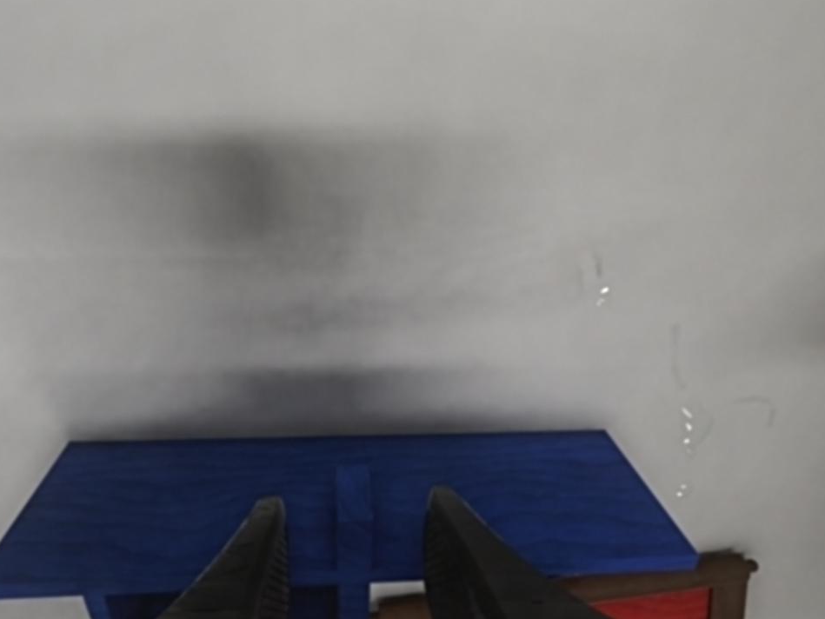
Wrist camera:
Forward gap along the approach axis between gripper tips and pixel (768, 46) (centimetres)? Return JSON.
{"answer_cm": 4.0}

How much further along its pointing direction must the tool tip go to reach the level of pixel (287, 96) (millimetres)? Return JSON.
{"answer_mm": 42}

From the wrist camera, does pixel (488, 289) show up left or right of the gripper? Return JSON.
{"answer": "right"}

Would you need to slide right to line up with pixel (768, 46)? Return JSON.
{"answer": true}

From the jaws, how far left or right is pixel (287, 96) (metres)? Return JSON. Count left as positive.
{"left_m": 0.013}

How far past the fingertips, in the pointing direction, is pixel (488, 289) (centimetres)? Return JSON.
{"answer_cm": 5.0}

